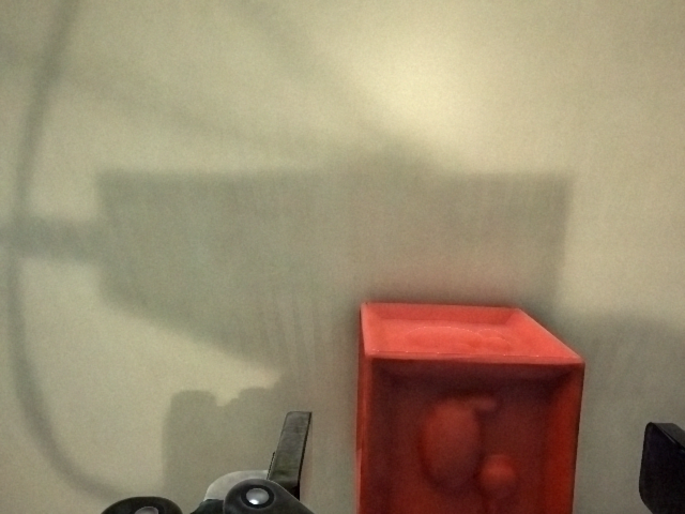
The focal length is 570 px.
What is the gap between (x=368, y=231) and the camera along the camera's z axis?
18.9 cm

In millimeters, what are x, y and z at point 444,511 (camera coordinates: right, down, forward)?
(27, 67, 149)

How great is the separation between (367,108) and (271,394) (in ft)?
0.34

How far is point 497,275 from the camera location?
0.19 metres

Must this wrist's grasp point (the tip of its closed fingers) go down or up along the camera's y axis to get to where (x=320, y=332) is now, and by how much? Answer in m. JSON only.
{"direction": "up", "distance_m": 0.023}

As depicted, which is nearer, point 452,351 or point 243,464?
point 452,351

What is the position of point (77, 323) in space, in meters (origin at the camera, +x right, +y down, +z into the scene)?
(-0.091, 0.023, 0.195)

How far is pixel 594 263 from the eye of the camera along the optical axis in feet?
0.62

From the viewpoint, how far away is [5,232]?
0.19 metres

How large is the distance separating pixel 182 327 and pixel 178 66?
8.6cm

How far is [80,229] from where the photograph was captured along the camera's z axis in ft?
0.62

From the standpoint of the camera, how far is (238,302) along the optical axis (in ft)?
0.63

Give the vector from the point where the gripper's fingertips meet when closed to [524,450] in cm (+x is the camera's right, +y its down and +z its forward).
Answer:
(1.1, 0.0, -1.6)

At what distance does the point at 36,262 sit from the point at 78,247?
0.01 meters

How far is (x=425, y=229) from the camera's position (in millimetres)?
189

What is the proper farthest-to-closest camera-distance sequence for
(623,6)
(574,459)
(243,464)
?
(243,464) > (623,6) > (574,459)

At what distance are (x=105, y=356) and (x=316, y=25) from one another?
13.1cm

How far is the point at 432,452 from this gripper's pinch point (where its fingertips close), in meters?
0.02

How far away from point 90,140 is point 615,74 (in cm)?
17.0

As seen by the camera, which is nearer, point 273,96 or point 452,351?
point 452,351

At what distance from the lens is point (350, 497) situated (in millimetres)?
204

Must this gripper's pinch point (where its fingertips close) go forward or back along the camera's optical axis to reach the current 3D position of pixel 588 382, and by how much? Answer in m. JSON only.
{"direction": "forward", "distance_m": 0.035}

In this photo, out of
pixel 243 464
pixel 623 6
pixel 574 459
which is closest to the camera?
pixel 574 459

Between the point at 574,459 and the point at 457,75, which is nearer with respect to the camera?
the point at 574,459

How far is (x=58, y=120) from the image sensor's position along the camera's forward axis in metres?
0.18

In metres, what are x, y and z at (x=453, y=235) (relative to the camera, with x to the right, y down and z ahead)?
(0.037, -0.007, 0.189)
